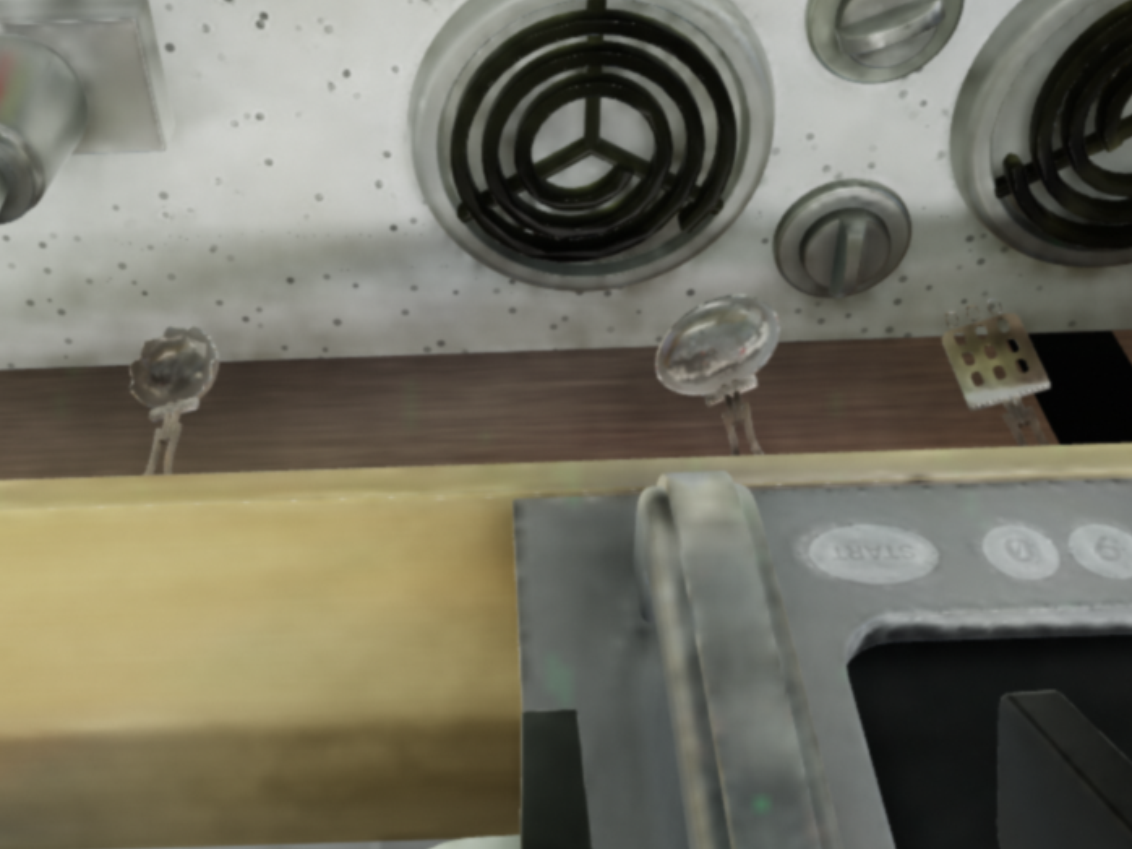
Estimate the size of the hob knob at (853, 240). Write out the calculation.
Real size ≈ 3.6 cm
Opposite edges: (809, 278), (881, 217)
Size in pixels = √((881 - 809)² + (278 - 217)²) = 94 px
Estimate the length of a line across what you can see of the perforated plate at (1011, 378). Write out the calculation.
Real size ≈ 2.7 cm
Opposite edges: (965, 397), (1042, 366)
Size in pixels = √((1042 - 965)² + (397 - 366)²) = 83 px
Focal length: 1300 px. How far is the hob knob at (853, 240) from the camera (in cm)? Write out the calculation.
Depth = focal length · real size / size in pixels = 1300 · 3.6 / 94 = 49.8 cm
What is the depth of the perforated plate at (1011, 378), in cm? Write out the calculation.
Depth = focal length · real size / size in pixels = 1300 · 2.7 / 83 = 42.3 cm
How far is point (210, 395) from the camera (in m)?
0.542
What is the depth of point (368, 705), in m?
0.312
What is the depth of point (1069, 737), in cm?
14.1
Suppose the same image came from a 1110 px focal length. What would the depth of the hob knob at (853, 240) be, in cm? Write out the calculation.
Depth = focal length · real size / size in pixels = 1110 · 3.6 / 94 = 42.5 cm
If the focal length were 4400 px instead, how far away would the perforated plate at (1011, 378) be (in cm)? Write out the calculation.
Depth = focal length · real size / size in pixels = 4400 · 2.7 / 83 = 143.1 cm
